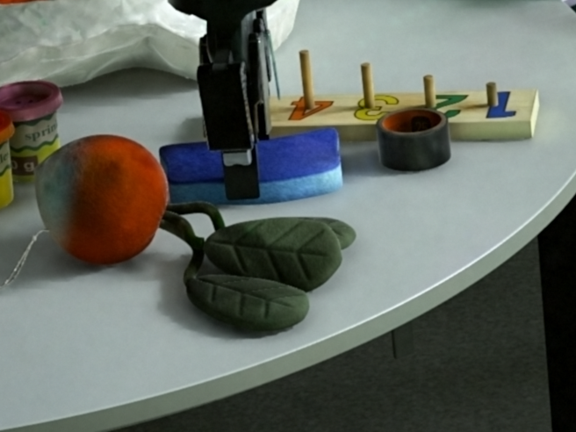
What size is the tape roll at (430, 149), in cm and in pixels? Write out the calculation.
Physical size ≈ 4.6 cm
Edge pixels: (377, 142), (449, 136)
Apparent size = √((449 - 377)² + (142 - 136)²) = 72 px
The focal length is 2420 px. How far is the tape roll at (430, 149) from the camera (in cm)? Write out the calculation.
Distance from the camera = focal length · physical size / apparent size = 2420 · 4.6 / 72 = 154.6 cm
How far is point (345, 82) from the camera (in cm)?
169.0
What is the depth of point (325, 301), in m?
1.381
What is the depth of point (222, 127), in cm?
146.8
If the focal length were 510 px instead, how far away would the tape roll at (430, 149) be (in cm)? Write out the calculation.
Distance from the camera = focal length · physical size / apparent size = 510 · 4.6 / 72 = 32.6 cm
